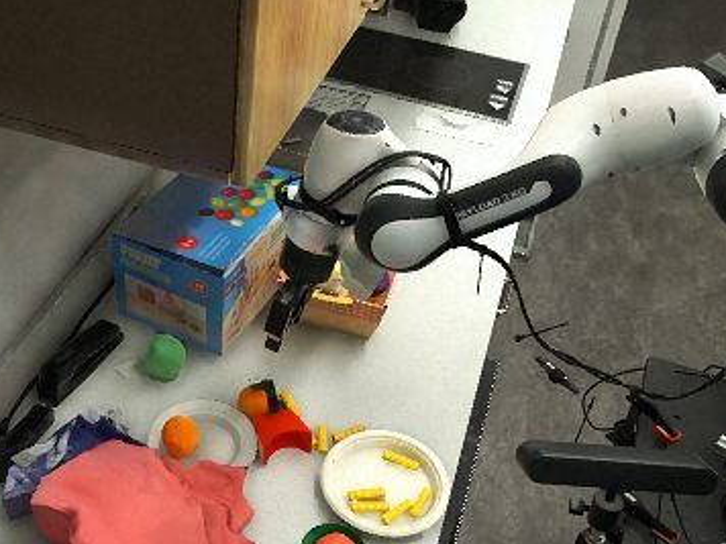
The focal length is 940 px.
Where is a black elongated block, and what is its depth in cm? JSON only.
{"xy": [56, 377], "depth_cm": 135.6}
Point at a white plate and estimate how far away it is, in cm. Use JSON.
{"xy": [366, 467], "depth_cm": 133.5}
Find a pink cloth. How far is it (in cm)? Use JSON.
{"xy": [111, 487], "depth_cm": 116.6}
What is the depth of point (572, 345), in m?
2.852
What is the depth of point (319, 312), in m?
1.520
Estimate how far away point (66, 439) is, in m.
1.264
